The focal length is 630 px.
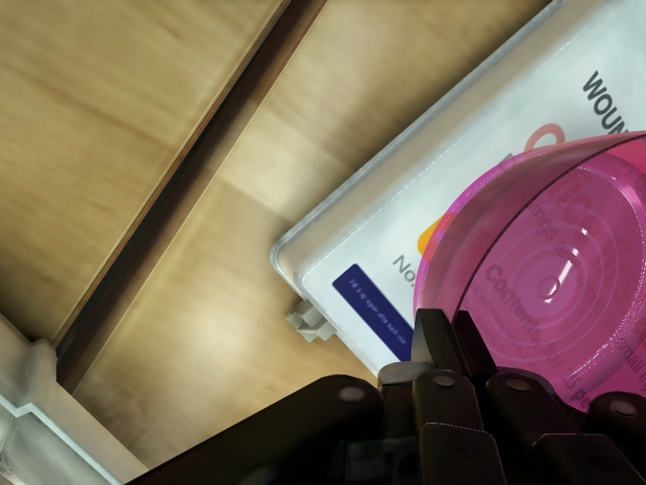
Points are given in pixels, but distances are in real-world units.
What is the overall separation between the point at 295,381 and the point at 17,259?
10.5 cm

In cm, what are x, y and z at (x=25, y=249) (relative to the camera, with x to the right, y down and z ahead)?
(-9.2, 0.2, 19.7)

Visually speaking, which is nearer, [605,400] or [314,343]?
[605,400]

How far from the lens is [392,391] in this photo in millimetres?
127

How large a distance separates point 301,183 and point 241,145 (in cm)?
2.4

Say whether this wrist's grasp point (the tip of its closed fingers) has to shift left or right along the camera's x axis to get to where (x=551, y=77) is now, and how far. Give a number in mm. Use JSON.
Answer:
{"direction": "right", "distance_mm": 43}

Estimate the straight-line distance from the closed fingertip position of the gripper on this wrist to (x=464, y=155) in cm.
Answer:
6.5

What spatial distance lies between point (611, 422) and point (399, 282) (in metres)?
0.101

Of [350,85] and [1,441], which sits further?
[350,85]

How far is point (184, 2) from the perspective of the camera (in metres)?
0.188

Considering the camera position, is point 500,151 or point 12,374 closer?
point 12,374

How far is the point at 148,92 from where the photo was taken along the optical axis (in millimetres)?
193

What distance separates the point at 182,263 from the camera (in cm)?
21.2

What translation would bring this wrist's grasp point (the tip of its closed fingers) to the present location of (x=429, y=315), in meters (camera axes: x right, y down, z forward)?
(-0.003, -0.008, -0.010)

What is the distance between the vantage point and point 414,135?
0.215m

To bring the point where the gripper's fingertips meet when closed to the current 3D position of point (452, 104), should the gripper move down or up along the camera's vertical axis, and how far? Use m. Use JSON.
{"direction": "up", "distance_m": 0.073}

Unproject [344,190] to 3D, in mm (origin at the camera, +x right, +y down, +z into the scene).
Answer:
(7, -18, 218)

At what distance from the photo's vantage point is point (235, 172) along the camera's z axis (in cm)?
20.8

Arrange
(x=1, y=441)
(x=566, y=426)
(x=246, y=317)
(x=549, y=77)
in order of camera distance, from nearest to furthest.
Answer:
1. (x=566, y=426)
2. (x=1, y=441)
3. (x=549, y=77)
4. (x=246, y=317)

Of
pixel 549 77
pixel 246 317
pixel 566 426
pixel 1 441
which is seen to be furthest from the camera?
pixel 246 317

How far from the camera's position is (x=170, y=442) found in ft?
0.761

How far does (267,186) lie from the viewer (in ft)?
0.697

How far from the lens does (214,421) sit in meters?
0.234

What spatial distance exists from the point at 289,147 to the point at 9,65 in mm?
85

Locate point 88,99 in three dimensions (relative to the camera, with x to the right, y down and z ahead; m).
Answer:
(-0.070, -0.042, 0.189)

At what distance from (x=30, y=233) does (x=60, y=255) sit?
1.1 centimetres

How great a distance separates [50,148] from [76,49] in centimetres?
3.0
